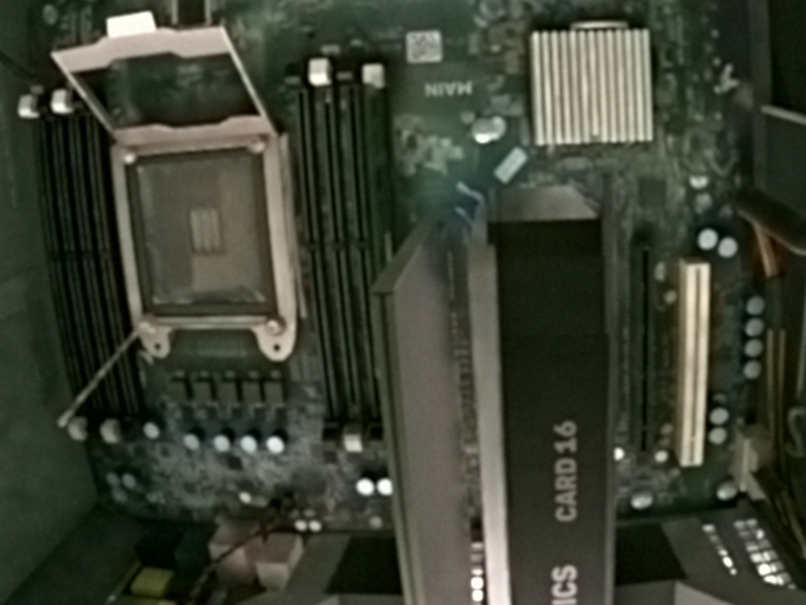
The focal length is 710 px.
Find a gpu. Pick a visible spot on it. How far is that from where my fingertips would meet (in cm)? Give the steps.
Where the fingertips would meet: pixel (507, 576), depth ≈ 8.4 cm
Gpu: pixel (552, 394), depth ≈ 5.3 cm
Forward = object depth − fingertip depth = 5.3 − 8.4 = -3.1 cm
Right of the fingertips ≈ 0.3 cm
Down from the fingertips ≈ -3.3 cm
Straight-line distance = √(forward² + right² + down²) = √((-3.1)² + 0.3² + (-3.3)²) = 4.5 cm
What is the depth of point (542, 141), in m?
0.253
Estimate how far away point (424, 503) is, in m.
0.066
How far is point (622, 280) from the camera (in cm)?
28.0
